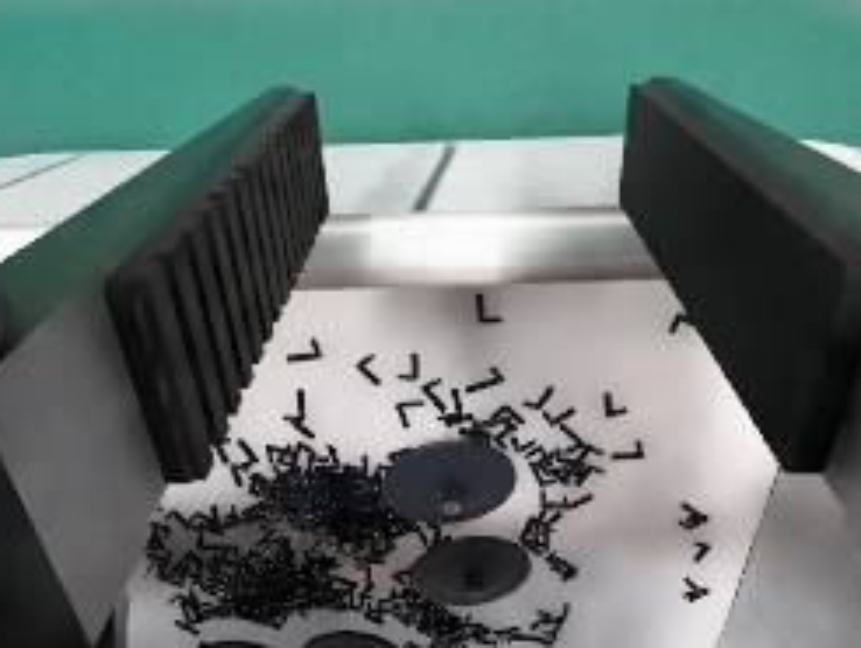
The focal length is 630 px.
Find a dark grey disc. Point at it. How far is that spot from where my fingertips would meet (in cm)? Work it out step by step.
Where the fingertips would meet: pixel (472, 142), depth ≈ 10.7 cm
Dark grey disc: pixel (481, 569), depth ≈ 32.9 cm
Forward = object depth - fingertip depth = 32.9 - 10.7 = 22.2 cm
Right of the fingertips ≈ 1.1 cm
Down from the fingertips ≈ 17.9 cm
Distance = sqrt(forward^2 + right^2 + down^2) = sqrt(22.2^2 + 1.1^2 + 17.9^2) = 28.5 cm
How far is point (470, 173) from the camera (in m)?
0.17
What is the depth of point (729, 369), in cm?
6.4
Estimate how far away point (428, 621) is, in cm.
35.8
